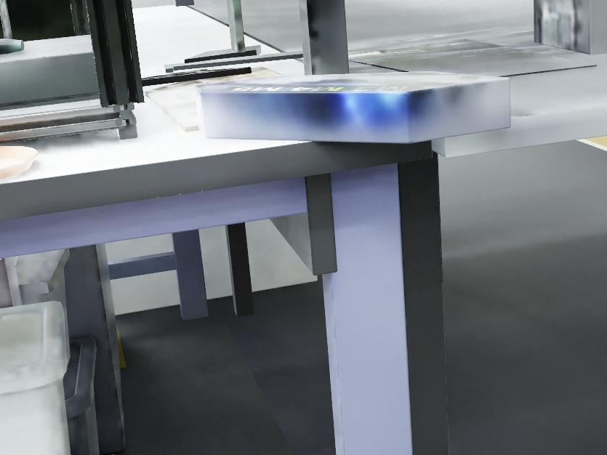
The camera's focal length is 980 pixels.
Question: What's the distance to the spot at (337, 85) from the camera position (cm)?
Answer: 88.6 cm.

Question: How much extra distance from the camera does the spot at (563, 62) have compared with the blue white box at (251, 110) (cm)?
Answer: 28.4 cm.

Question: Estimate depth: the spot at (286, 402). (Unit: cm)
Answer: 227.8 cm.

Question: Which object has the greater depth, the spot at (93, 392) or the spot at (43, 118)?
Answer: The spot at (93, 392).

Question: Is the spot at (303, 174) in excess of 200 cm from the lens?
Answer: No.

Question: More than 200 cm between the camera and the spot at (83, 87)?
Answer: No.

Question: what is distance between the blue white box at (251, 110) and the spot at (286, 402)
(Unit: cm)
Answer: 147.7 cm.

